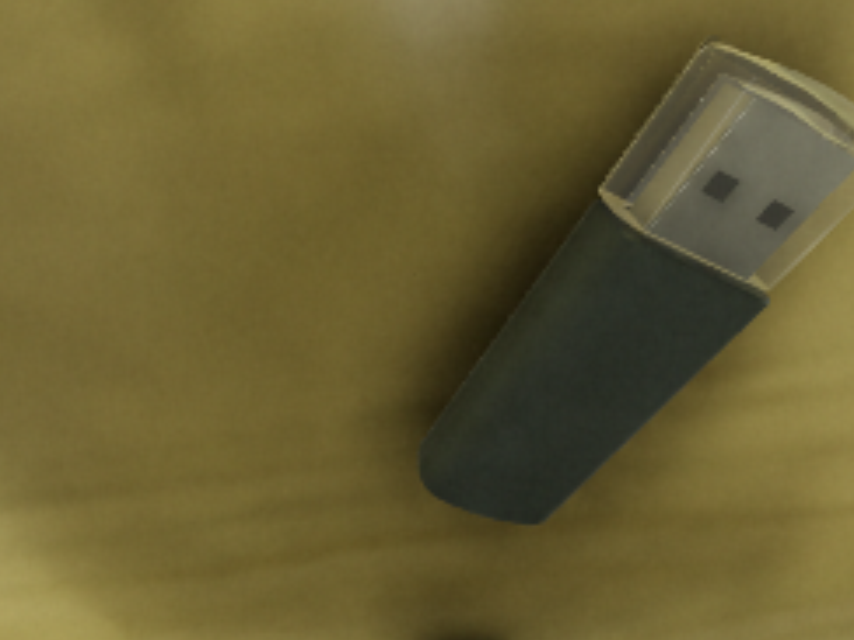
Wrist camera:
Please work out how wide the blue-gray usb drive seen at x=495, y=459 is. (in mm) Approximately 18mm
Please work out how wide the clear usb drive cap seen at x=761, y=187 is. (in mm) Approximately 18mm
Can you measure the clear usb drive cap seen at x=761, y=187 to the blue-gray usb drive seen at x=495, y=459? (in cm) Approximately 3.6cm
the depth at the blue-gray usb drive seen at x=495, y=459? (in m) Approximately 0.062m
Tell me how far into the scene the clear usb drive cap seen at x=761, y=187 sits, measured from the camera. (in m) Approximately 0.045m
